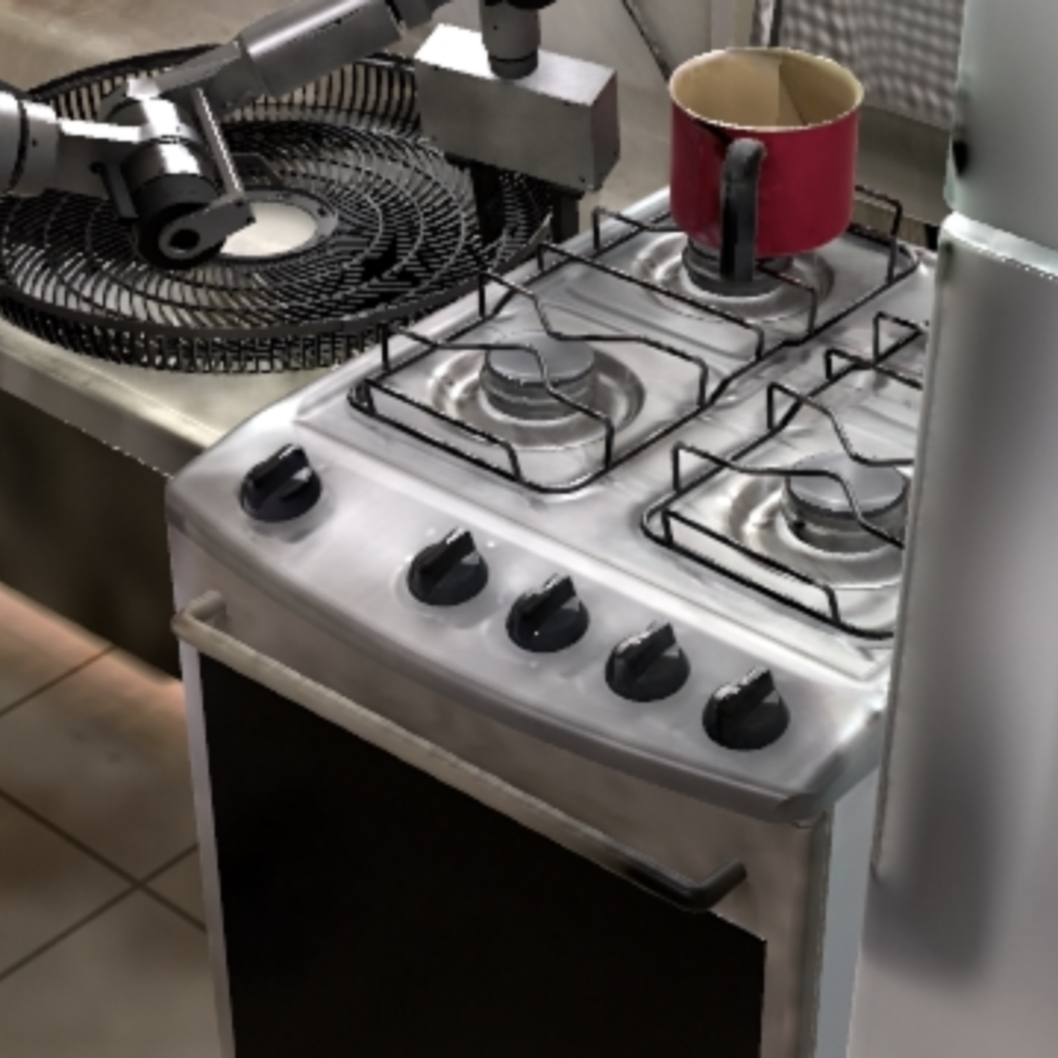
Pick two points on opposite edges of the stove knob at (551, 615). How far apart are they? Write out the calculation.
Physical span ≈ 4.7 cm
Opposite edges: (508, 637), (581, 601)
Span in the image = √((581 − 508)² + (637 − 601)²) = 81 px
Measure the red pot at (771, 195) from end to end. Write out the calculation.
Physical span ≈ 12.7 cm
Opposite edges: (670, 164), (854, 164)
Span in the image = 854 − 670 = 184 px
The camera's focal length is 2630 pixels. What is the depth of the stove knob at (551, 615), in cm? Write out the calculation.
Distance from the camera = focal length × physical span ÷ span in the image = 2630 × 4.7 ÷ 81 = 152.6 cm
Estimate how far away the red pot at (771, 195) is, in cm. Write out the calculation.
Distance from the camera = focal length × physical span ÷ span in the image = 2630 × 12.7 ÷ 184 = 181.5 cm
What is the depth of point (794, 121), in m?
1.90
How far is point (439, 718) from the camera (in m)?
1.60
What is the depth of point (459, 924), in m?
1.68
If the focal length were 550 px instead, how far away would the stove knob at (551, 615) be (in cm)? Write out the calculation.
Distance from the camera = focal length × physical span ÷ span in the image = 550 × 4.7 ÷ 81 = 31.9 cm
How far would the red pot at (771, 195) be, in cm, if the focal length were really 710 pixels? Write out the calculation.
Distance from the camera = focal length × physical span ÷ span in the image = 710 × 12.7 ÷ 184 = 49.0 cm
